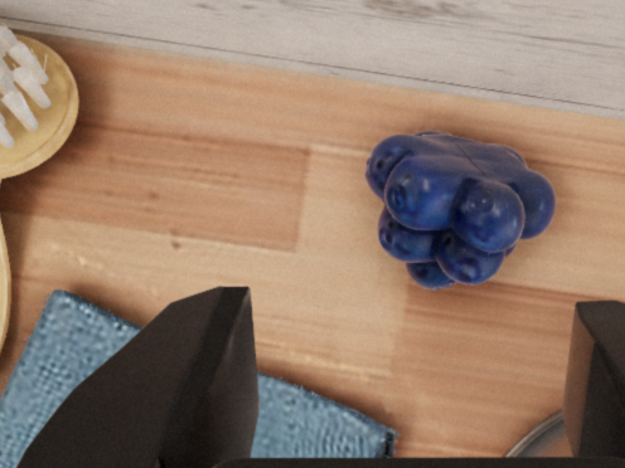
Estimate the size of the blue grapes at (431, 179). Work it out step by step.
Actual span ≈ 4.0 cm
Edge pixels: (389, 136), (506, 257)
Span in the image = √((506 - 389)² + (257 - 136)²) = 168 px
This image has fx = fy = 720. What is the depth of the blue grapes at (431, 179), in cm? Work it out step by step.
Distance from the camera = focal length × actual span / span in the image = 720 × 4.0 / 168 = 17.1 cm
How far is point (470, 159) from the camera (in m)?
0.175
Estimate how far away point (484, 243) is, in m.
0.162
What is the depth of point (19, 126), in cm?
18.3
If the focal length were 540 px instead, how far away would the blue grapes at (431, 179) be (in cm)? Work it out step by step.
Distance from the camera = focal length × actual span / span in the image = 540 × 4.0 / 168 = 12.9 cm
